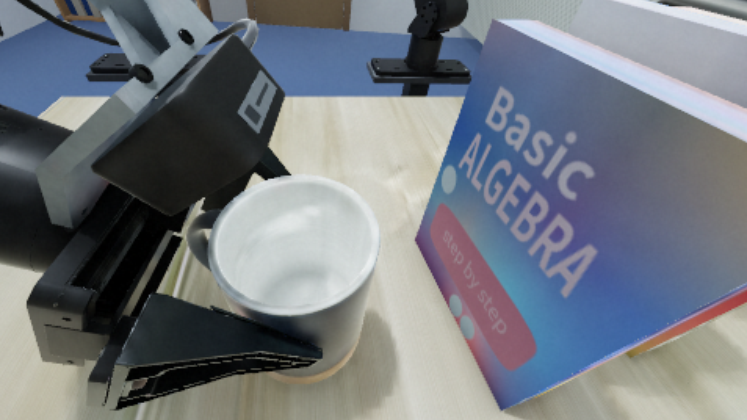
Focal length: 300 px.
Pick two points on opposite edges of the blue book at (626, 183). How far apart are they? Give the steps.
Actual span: about 14.2 cm
Edges: (547, 25), (694, 317)
Span in the image = sqrt((694 - 547)^2 + (317 - 25)^2) = 327 px
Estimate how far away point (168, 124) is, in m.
0.07
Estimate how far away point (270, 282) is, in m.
0.21
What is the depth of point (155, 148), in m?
0.07
